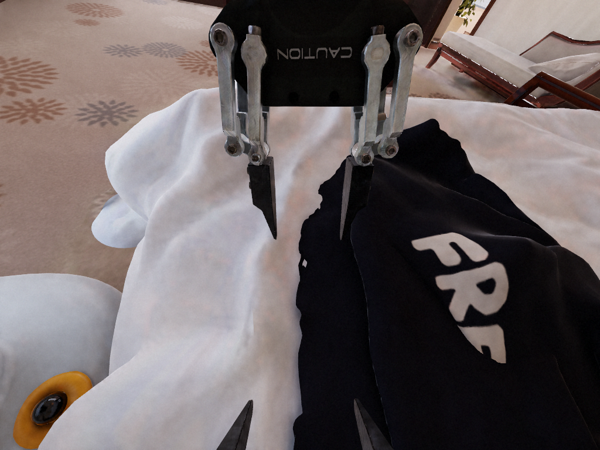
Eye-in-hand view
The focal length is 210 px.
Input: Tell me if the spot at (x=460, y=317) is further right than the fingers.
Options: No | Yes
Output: Yes
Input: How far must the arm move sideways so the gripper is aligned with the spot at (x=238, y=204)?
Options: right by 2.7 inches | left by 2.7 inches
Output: left by 2.7 inches
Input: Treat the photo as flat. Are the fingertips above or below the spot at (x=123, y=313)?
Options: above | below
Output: below
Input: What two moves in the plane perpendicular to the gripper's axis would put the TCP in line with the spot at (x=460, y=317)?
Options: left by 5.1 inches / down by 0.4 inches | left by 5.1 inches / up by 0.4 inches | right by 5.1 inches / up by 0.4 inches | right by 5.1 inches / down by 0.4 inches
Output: right by 5.1 inches / up by 0.4 inches
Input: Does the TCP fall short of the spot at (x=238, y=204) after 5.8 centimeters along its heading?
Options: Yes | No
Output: Yes
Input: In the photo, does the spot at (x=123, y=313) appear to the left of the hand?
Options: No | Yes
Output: Yes
